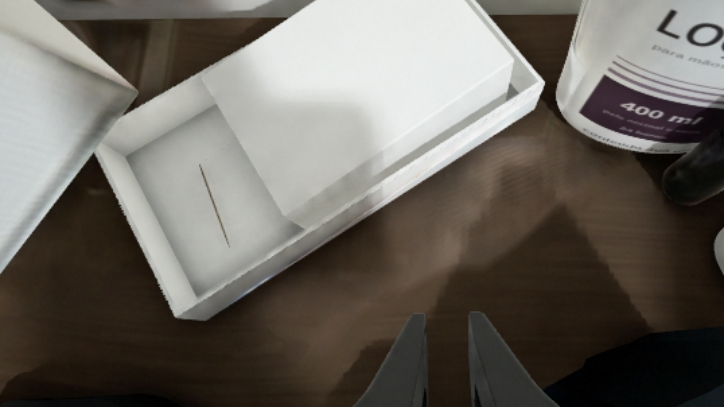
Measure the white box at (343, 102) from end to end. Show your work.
Physical size ≈ 16.5 cm
Edge pixels: (136, 236), (484, 12)
Size in pixels = √((484 − 136)² + (236 − 12)²) = 414 px
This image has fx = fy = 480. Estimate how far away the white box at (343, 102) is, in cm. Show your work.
Depth = focal length × physical size / size in pixels = 480 × 16.5 / 414 = 19.1 cm
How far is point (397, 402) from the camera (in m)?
0.070
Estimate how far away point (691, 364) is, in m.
0.133
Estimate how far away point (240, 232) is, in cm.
20.6
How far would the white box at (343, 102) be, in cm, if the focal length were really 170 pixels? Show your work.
Depth = focal length × physical size / size in pixels = 170 × 16.5 / 414 = 6.8 cm
